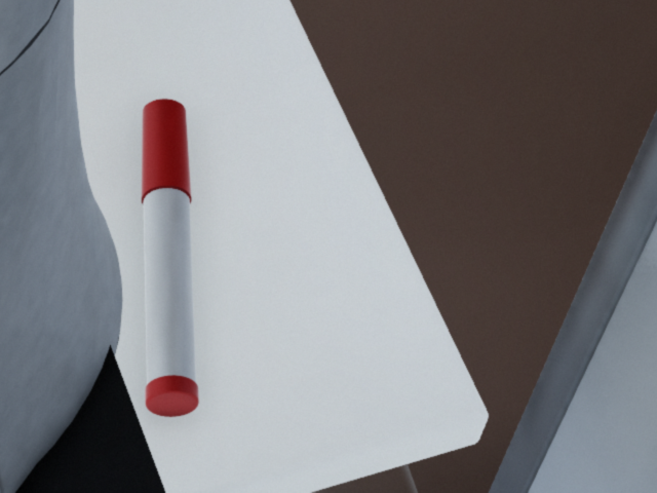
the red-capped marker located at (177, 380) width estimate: 17 mm
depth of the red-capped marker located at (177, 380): 695 mm
